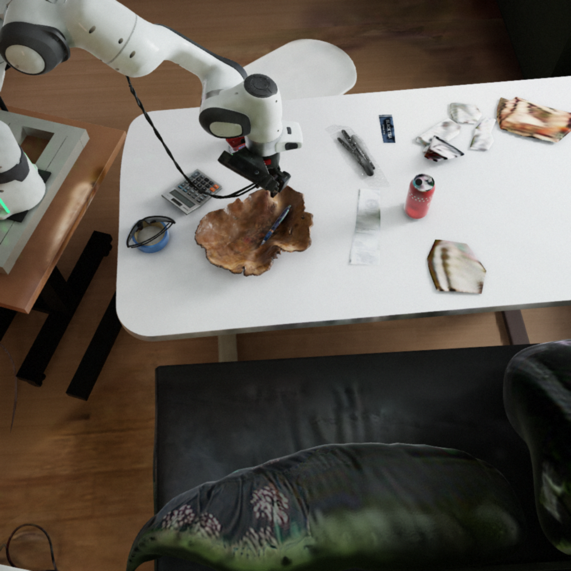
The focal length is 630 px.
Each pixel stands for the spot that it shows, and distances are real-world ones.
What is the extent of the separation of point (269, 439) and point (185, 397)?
0.251 metres

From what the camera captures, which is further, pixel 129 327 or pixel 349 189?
pixel 349 189

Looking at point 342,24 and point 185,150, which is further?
point 342,24

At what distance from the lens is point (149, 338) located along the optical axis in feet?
5.052

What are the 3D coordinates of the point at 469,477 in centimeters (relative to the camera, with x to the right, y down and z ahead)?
(41.6, 43.3, 142.2)

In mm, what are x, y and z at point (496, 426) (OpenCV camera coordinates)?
(546, 364, 1630)

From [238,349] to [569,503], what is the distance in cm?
131.0

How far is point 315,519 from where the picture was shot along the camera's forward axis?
51.96 inches

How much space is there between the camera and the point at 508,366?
160.0cm

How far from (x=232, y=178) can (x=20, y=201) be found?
56.0 centimetres

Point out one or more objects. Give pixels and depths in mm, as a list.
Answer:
- white strip (369,207): 1714 mm
- elongated white grey slab (484,140): 1823 mm
- dark upholstery (367,527): 1315 mm
- flat whitish slab (451,130): 1841 mm
- flat polygonal slab (460,261): 1616 mm

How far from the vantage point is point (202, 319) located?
155.4cm

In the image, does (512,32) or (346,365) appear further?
(512,32)

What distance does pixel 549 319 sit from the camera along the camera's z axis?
236.1 centimetres

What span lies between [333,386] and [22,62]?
1.058 metres

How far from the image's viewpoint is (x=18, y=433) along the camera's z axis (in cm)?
216.5

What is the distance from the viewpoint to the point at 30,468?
2.107 m

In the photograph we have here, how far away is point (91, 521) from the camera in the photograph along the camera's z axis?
202.2 cm
